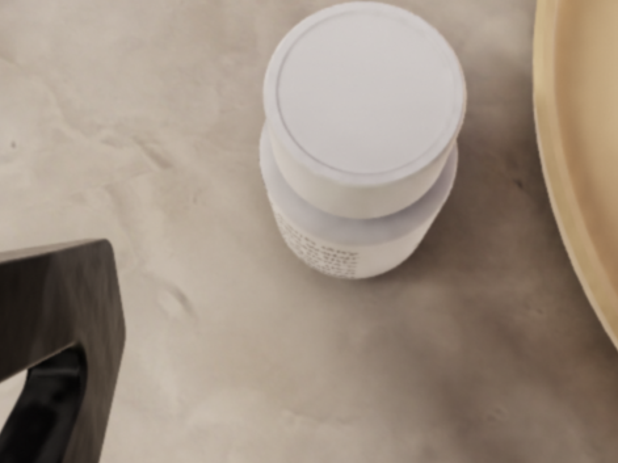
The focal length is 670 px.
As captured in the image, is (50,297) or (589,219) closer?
(50,297)

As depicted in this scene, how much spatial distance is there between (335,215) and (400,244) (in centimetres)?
1.5

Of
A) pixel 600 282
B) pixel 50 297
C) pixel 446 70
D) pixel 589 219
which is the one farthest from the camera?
pixel 589 219

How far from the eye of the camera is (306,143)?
8.9cm

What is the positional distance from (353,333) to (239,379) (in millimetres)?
26

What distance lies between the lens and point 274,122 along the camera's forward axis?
89mm

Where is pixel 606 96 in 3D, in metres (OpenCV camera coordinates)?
(0.066, -0.030, 0.147)

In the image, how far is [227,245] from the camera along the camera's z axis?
0.483 ft

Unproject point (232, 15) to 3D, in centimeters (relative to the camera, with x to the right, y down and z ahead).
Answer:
(-1.8, -5.1, 16.0)

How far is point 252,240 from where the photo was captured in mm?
147

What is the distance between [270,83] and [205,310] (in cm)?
6.7

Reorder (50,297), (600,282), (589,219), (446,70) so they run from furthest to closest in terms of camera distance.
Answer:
1. (589,219)
2. (600,282)
3. (446,70)
4. (50,297)

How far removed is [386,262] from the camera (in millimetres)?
128

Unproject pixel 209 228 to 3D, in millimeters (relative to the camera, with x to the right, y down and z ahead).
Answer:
(-22, -1, 148)

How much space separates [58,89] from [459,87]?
10.4 centimetres

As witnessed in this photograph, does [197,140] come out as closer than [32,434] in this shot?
No

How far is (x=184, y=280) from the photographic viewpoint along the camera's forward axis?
5.75 inches

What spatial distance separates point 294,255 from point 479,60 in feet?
0.207

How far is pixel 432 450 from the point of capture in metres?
0.136

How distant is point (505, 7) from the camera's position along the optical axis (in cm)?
15.8

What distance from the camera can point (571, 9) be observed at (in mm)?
146

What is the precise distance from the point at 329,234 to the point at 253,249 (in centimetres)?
4.3

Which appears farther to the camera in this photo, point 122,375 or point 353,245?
point 122,375
